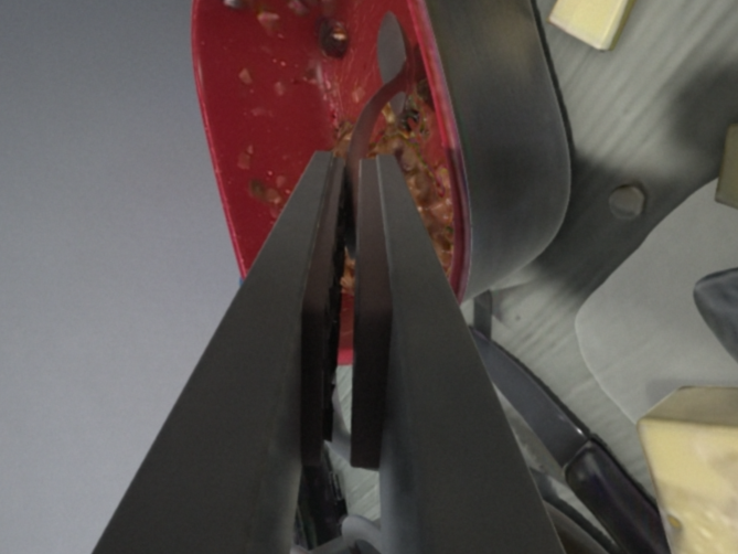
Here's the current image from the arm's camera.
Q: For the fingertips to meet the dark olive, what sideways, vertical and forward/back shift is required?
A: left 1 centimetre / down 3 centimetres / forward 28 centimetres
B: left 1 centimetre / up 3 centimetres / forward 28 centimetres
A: B
